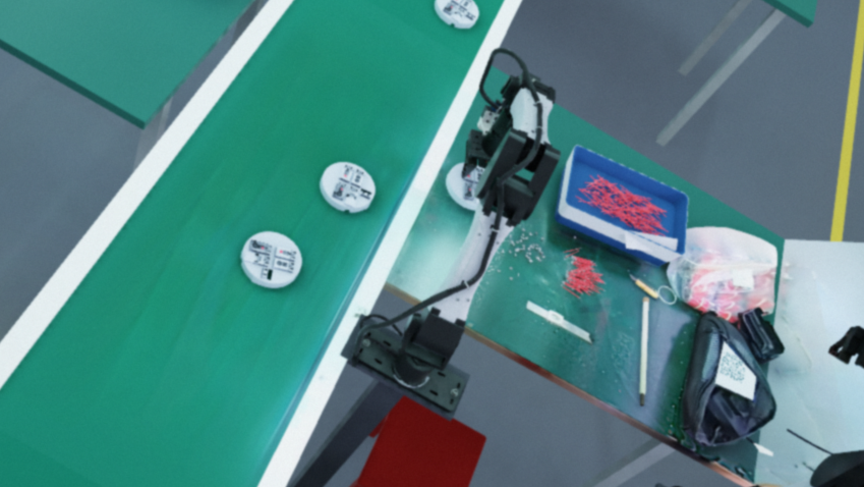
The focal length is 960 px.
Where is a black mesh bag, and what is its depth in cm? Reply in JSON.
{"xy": [742, 417], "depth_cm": 181.1}
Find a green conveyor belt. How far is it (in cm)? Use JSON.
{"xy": [121, 361], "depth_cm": 150.3}
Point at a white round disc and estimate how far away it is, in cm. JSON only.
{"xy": [339, 184], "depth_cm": 181.7}
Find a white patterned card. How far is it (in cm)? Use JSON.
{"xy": [730, 378], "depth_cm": 183.8}
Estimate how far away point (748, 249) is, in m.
2.119
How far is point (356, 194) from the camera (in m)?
1.821
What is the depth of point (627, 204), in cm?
204.0
